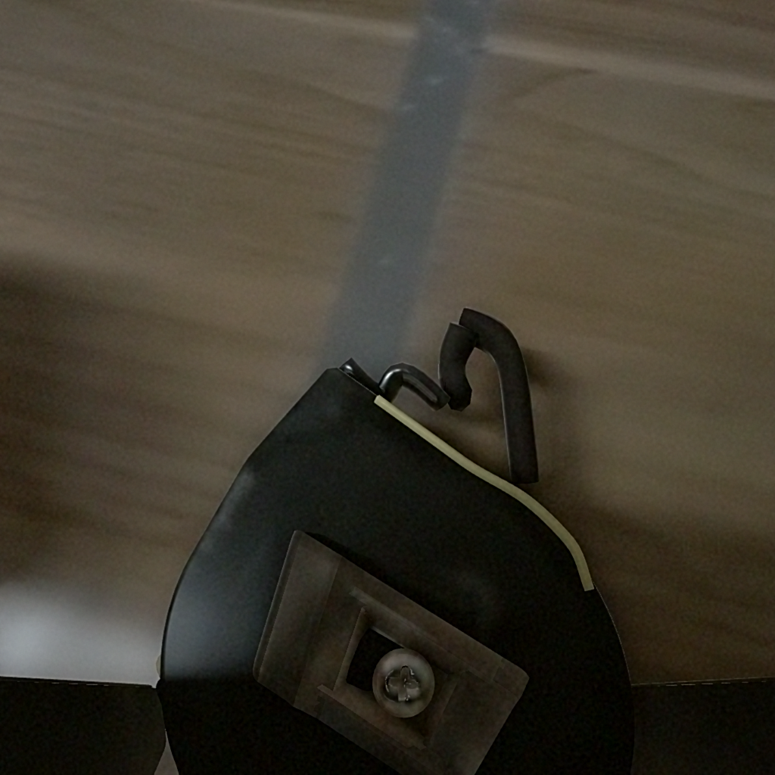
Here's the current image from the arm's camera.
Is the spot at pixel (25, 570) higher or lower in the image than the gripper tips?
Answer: In the image, the spot at pixel (25, 570) appears higher than the gripper tips.
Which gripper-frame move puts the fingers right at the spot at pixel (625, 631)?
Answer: The gripper-frame move from the fingertips to the spot at pixel (625, 631) is 4.6 centimeters to the right, 0.3 centimeters up and 1.7 centimeters forward.
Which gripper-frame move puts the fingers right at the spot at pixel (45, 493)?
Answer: The gripper-frame move from the fingertips to the spot at pixel (45, 493) is 7.1 centimeters to the left, 2.4 centimeters up and 3.4 centimeters forward.
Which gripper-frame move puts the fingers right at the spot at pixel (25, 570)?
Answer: The gripper-frame move from the fingertips to the spot at pixel (25, 570) is 7.2 centimeters to the left, 1.2 centimeters up and 2.5 centimeters forward.
